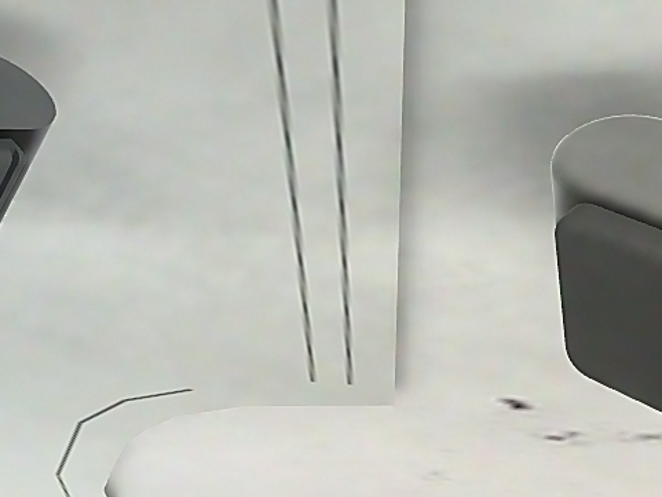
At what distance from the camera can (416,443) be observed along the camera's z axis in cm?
27.2

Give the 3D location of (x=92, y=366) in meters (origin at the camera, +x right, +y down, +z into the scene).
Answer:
(-0.040, 0.020, 0.245)

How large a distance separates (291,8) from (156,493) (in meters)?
0.190

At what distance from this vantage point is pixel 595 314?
0.137 meters

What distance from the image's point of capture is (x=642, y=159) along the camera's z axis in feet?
0.446

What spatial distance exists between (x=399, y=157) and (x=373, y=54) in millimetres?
22

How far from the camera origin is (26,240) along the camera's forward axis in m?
0.203

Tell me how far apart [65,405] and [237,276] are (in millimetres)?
71

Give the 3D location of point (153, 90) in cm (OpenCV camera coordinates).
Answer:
(-2.0, -1.8, 16.4)

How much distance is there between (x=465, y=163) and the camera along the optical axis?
0.585 feet

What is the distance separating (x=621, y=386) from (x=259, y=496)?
181 mm

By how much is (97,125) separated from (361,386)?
84mm

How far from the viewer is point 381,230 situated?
19.0 centimetres

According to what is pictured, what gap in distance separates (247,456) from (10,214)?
106mm

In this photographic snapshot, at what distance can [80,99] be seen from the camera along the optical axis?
0.168 m

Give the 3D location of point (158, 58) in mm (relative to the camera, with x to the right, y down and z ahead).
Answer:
(-19, -21, 158)

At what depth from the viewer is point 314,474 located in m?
0.294

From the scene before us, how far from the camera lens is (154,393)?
0.253 meters
